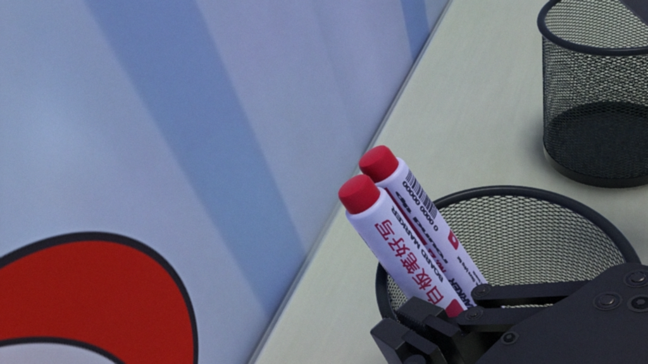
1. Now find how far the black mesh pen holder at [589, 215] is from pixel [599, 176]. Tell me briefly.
~6.6 in
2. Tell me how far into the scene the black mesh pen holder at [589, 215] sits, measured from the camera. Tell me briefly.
The camera is 7.9 in from the black mesh pen holder at [589, 215].
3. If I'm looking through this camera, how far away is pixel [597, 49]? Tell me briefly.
Depth: 11.0 in.
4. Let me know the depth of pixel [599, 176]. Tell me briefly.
Somewhere near 13.7 in.
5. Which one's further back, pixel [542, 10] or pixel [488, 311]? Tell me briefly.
That's pixel [542, 10].
